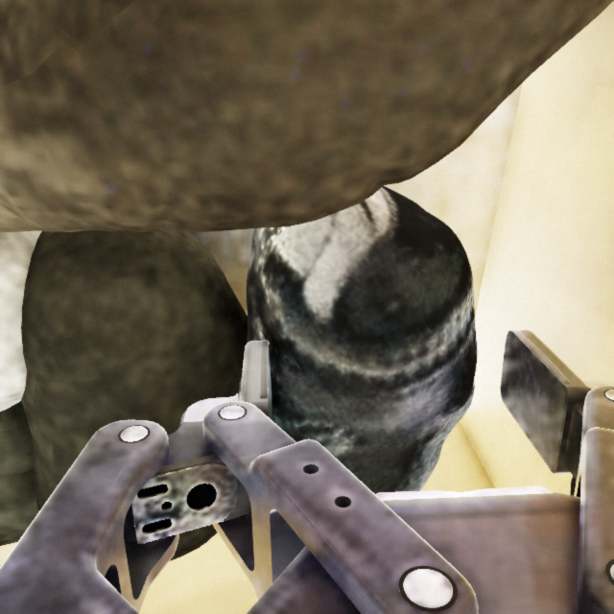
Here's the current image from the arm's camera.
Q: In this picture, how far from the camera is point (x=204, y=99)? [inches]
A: It's roughly 3.6 in from the lens.
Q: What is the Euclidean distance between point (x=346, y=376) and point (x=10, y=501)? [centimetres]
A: About 11.2 cm apart.
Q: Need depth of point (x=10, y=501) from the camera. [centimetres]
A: Looks like 18.1 cm.
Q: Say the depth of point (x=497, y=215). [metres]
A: I'd estimate 0.223 m.
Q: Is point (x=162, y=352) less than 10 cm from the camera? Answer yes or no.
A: no
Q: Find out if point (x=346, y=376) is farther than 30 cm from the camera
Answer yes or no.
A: no
